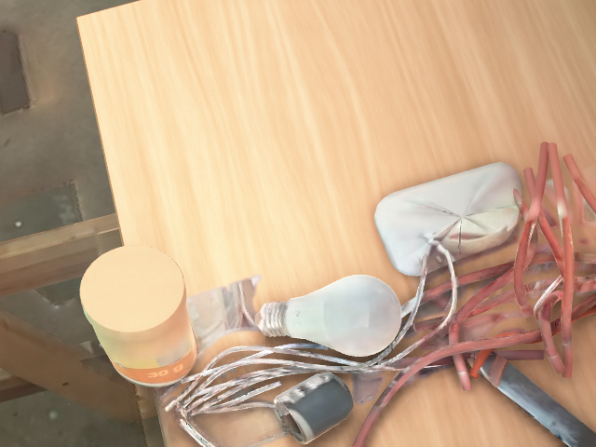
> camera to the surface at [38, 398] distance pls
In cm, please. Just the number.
214
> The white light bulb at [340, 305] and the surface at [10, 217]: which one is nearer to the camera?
white light bulb at [340, 305]
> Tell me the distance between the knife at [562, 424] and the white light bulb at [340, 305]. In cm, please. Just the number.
18
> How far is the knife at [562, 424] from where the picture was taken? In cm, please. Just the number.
126
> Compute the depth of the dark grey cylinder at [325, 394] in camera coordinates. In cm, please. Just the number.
125
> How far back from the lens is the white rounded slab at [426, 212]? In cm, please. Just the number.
135
